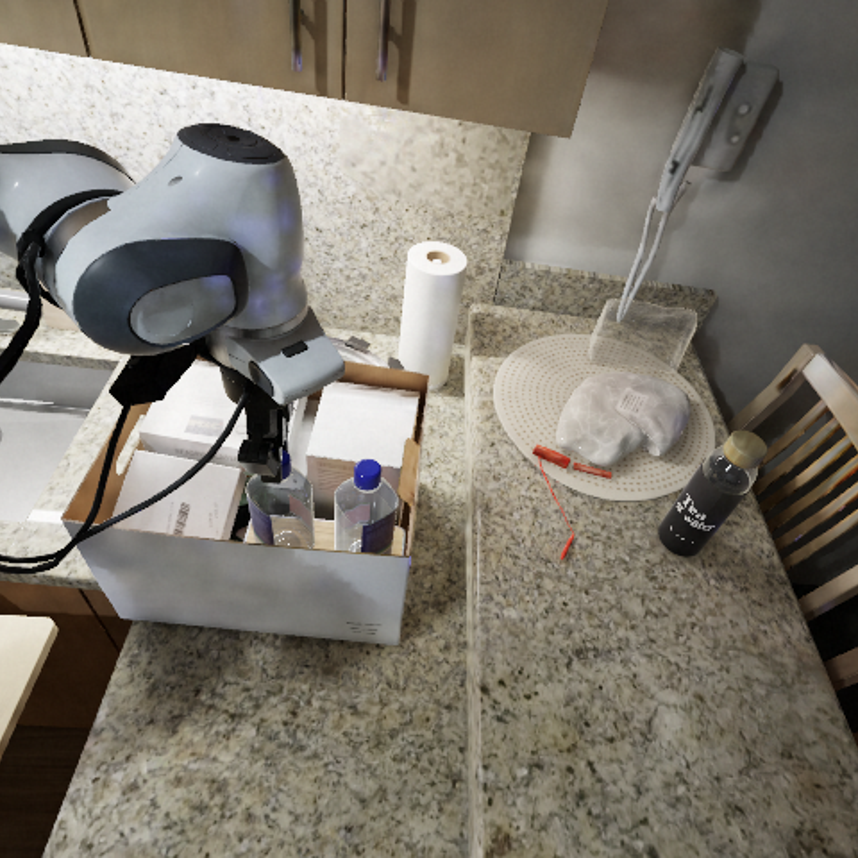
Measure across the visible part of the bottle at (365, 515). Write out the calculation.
True span ≈ 7.3 cm
Edge pixels: (334, 515), (396, 515)
Apparent span = 396 - 334 = 62 px
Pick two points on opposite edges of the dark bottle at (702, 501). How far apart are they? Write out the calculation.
True span ≈ 7.1 cm
Edge pixels: (683, 488), (726, 518)
Apparent span = sqrt((726 - 683)^2 + (518 - 488)^2) = 52 px
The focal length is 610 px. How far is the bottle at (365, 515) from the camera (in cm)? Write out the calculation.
Distance = focal length * true span / apparent span = 610 * 7.3 / 62 = 71.8 cm
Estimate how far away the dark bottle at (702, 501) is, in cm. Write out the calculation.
Distance = focal length * true span / apparent span = 610 * 7.1 / 52 = 83.3 cm
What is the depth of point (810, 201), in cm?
116.1
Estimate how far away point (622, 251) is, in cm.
124.1
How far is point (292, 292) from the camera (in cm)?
48.8
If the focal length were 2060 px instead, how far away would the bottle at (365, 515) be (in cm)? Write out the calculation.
Distance = focal length * true span / apparent span = 2060 * 7.3 / 62 = 242.5 cm
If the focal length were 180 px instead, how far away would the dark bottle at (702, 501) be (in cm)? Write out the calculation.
Distance = focal length * true span / apparent span = 180 * 7.1 / 52 = 24.6 cm
